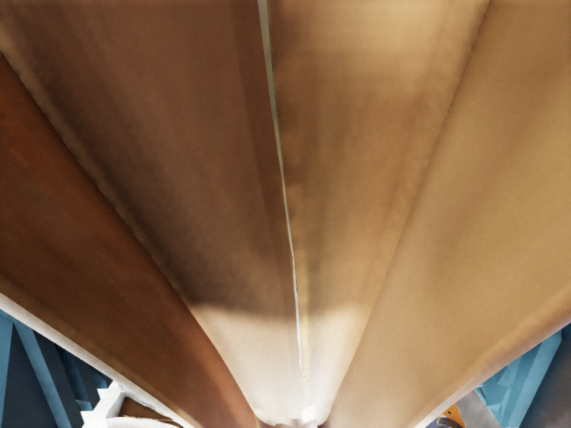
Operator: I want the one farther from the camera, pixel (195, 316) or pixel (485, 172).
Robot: pixel (195, 316)
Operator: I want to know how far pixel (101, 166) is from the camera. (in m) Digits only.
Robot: 0.040
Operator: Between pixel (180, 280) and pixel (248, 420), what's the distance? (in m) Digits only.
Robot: 0.085
